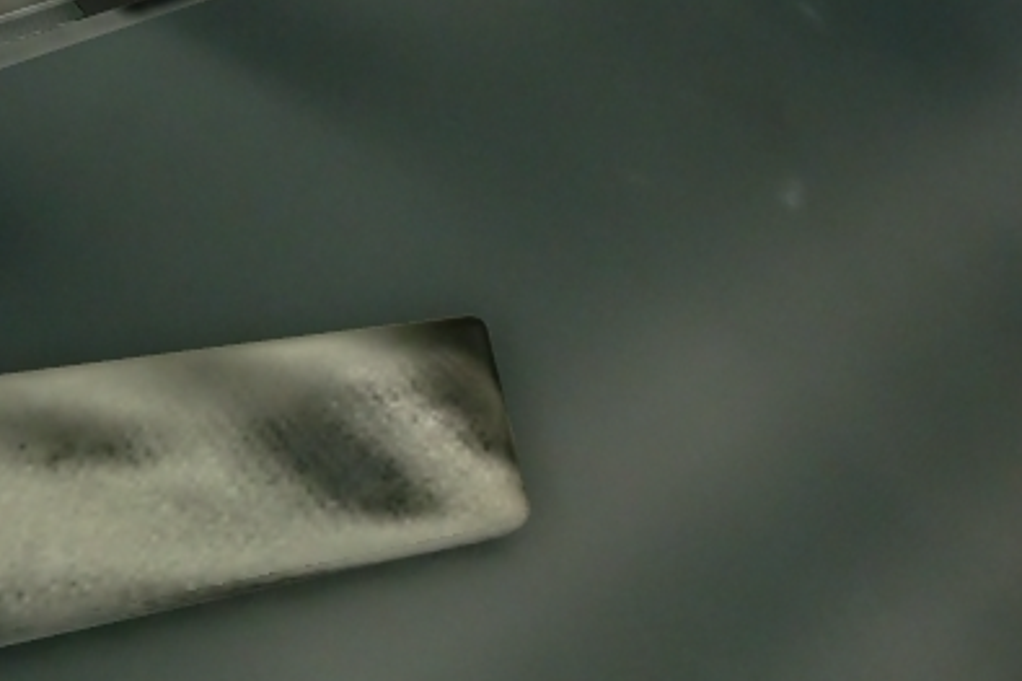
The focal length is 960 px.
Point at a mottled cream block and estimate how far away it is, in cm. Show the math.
Location: (109, 513)
Edge pixels: (116, 360), (170, 610)
Apparent size = √((170 − 116)² + (610 − 360)²) = 256 px
True size ≈ 5.4 cm
Depth = focal length × true size / apparent size = 960 × 5.4 / 256 = 20.2 cm
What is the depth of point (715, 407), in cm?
25.6
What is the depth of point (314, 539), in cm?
19.9
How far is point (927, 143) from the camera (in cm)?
32.4
